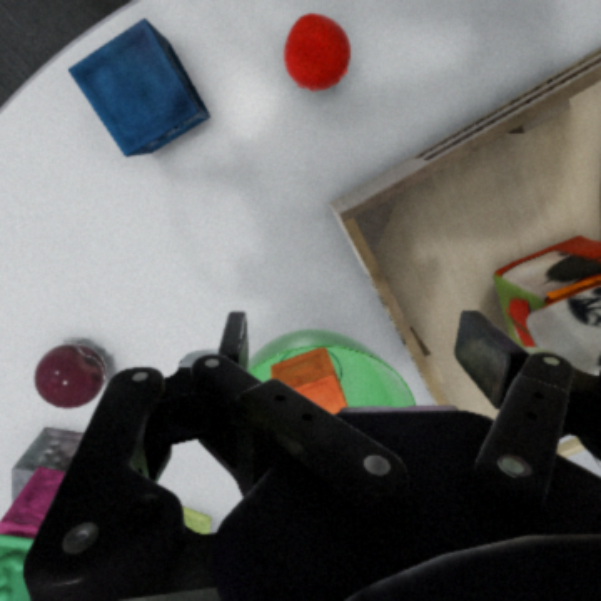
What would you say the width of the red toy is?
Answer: roughly 4.1 centimetres
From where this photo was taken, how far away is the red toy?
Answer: roughly 23.6 centimetres
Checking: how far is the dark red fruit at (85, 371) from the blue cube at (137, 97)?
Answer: roughly 20.9 centimetres
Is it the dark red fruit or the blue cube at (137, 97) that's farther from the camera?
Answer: the dark red fruit
